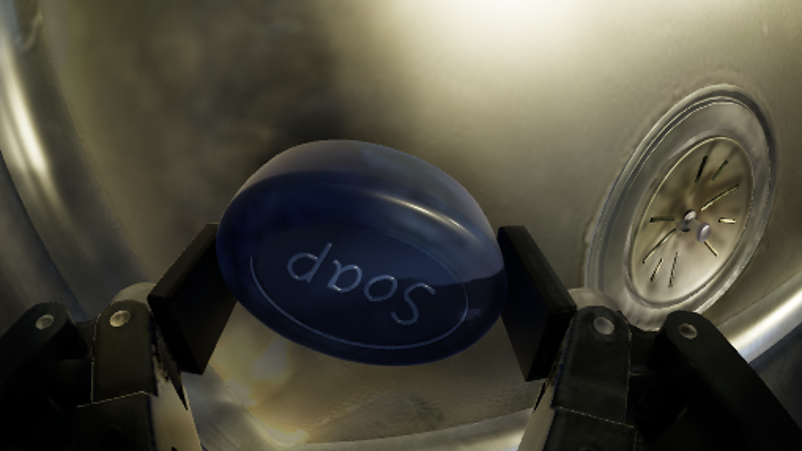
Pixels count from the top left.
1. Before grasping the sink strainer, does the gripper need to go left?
No
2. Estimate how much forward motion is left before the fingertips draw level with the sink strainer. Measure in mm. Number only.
17
